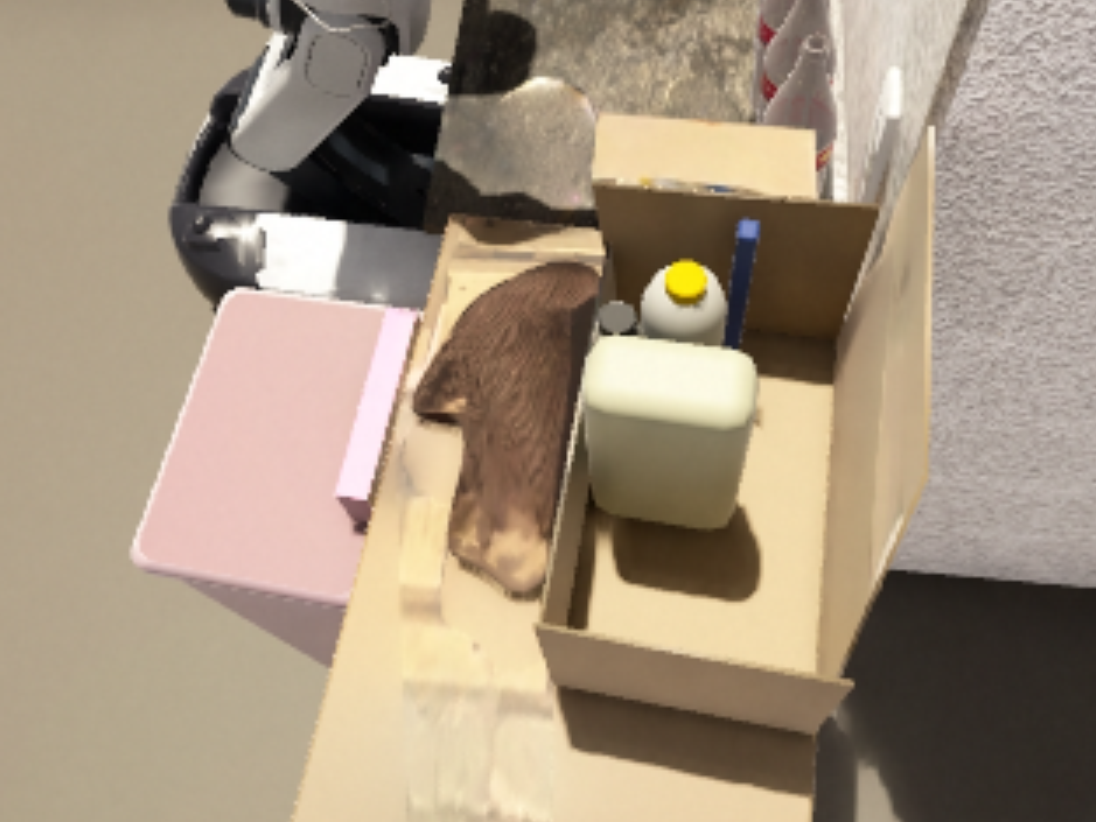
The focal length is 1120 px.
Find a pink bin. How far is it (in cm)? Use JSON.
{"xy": [292, 494], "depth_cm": 135.5}
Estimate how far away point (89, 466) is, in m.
2.35
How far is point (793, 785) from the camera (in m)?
1.06
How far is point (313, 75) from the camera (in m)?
1.84
